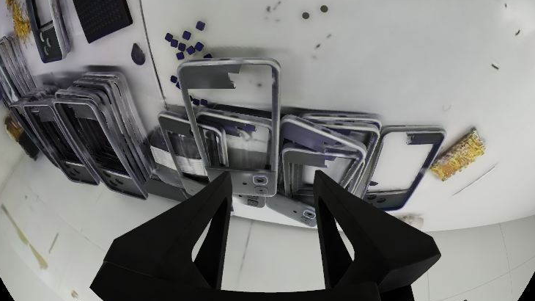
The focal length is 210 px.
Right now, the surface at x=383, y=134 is 13.3 cm from the gripper tips.
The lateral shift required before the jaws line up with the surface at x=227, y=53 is 3.8 cm to the left.
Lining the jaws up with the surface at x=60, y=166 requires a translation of 36.5 cm to the left and 8.5 cm down.
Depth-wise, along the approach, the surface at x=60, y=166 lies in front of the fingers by 8.1 cm.
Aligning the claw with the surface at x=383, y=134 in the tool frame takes 11.1 cm to the right and 1.1 cm down.
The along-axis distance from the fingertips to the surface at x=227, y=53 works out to 8.8 cm.
